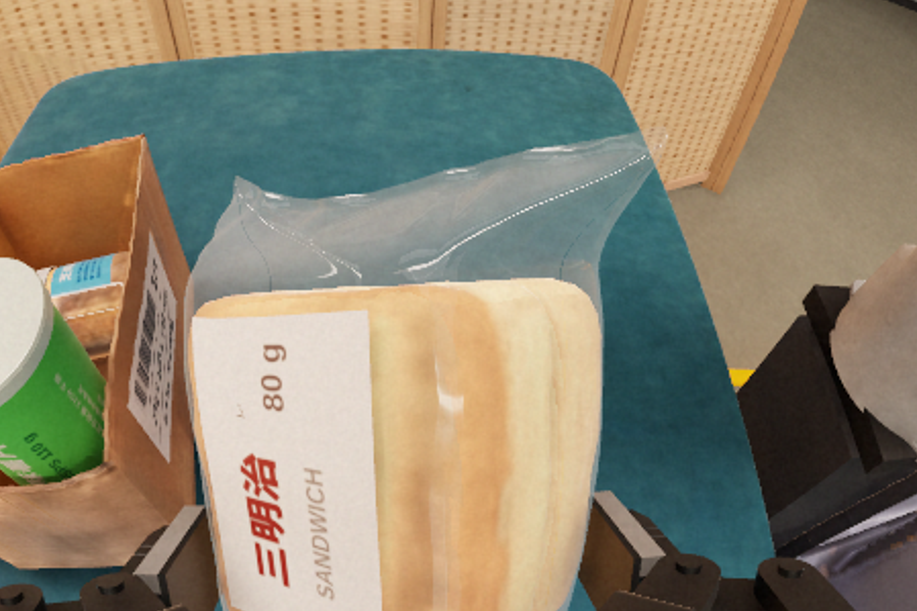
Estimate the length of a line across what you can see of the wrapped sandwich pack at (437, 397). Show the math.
Real span ≈ 8.3 cm
Opposite edges: (188, 401), (602, 395)
Span in the image = √((602 - 188)² + (401 - 395)²) = 414 px
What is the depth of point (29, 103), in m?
1.117
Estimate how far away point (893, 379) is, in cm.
38.8
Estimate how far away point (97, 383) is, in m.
0.270
